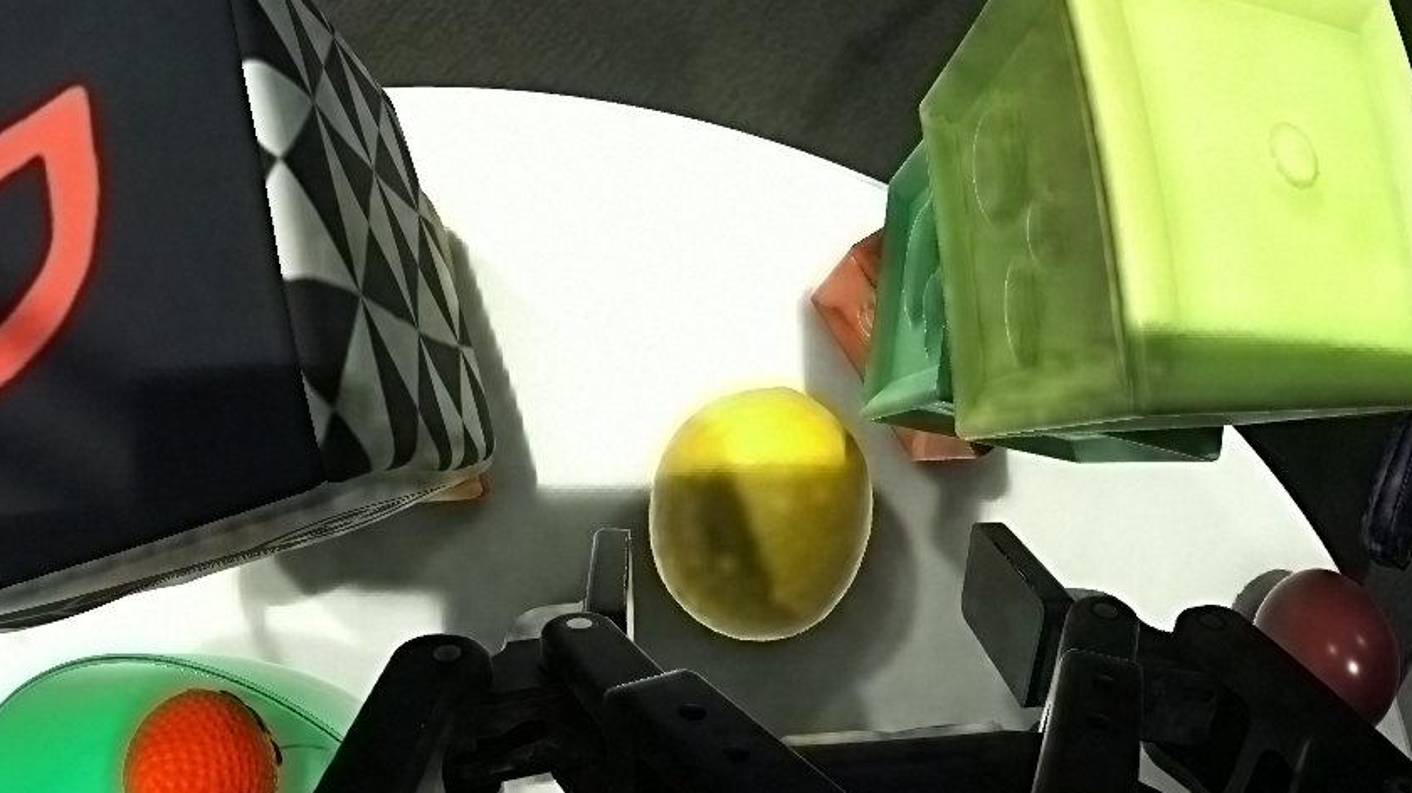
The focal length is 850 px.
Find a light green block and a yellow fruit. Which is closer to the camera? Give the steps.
Light green block: at (1140, 74), depth ≈ 6.6 cm
Yellow fruit: at (721, 513), depth ≈ 17.6 cm
Depths: 6.6 < 17.6
Closer: light green block
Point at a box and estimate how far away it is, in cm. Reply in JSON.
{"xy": [195, 315], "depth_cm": 7.2}
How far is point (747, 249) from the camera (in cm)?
22.5
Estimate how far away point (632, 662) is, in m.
0.11
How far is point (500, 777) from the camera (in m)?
0.12
